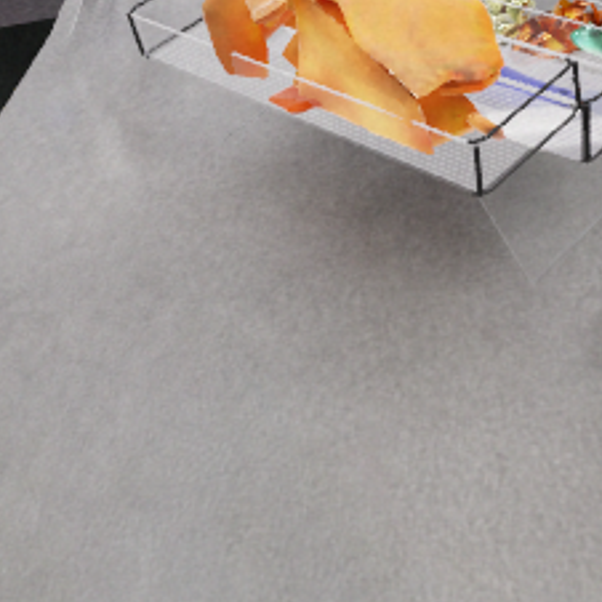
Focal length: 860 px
| the orange rubber gloves at (382, 30) depth from viewpoint | 369 mm |
| the surface at (115, 454) observed depth | 421 mm |
| nearer to lens (the surface at (75, 430) / the surface at (451, 11)) | the surface at (451, 11) |
